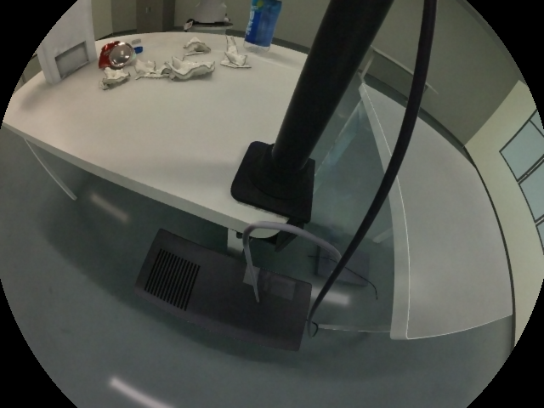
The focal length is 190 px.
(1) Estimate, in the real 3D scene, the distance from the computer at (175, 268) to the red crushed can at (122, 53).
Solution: 51 centimeters
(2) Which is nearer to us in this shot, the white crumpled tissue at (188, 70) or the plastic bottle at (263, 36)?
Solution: the white crumpled tissue
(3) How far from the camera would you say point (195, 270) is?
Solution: 42 centimeters
